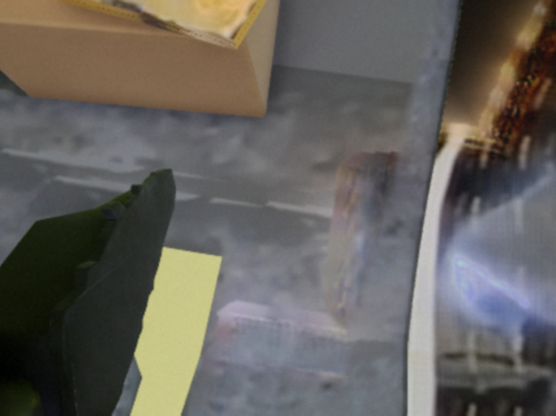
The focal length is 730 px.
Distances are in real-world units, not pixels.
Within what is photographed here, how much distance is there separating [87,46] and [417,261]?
16.1cm

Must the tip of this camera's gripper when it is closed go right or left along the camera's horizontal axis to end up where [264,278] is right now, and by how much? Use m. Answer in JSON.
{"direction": "left", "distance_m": 0.021}

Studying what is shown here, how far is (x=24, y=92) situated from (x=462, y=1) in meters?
0.21

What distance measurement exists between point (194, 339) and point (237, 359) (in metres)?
0.02

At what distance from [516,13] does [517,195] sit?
0.280 feet

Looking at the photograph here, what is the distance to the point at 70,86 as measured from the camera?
32.2 cm

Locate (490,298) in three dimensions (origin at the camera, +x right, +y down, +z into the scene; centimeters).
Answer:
(8.9, 3.8, 30.8)

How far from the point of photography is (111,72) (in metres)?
0.30

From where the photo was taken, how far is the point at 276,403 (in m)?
0.31

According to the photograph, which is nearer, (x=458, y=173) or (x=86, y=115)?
(x=458, y=173)

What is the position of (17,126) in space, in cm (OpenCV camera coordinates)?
(-12.1, -3.8, 34.3)

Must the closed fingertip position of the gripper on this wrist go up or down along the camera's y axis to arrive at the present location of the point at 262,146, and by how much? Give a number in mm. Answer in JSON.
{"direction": "up", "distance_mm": 22}

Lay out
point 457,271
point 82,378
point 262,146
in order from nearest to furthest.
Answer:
1. point 82,378
2. point 457,271
3. point 262,146

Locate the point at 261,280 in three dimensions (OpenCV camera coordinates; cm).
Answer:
(-0.7, 3.1, 32.0)

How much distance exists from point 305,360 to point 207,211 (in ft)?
0.26

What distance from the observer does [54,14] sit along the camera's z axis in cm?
26.2

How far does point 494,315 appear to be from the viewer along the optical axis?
30.6 centimetres

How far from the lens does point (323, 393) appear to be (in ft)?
1.01

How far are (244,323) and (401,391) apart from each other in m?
0.07

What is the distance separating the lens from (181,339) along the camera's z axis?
0.31 meters

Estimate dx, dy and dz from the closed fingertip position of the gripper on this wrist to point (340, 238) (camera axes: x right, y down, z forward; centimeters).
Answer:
(1.1, 2.0, 18.7)

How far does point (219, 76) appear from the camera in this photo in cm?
28.9

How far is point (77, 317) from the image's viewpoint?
81mm

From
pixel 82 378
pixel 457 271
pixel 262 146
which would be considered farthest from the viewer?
pixel 262 146

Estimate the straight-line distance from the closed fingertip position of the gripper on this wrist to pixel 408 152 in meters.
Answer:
0.20

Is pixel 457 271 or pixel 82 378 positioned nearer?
pixel 82 378

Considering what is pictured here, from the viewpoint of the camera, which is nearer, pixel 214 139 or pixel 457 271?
pixel 457 271
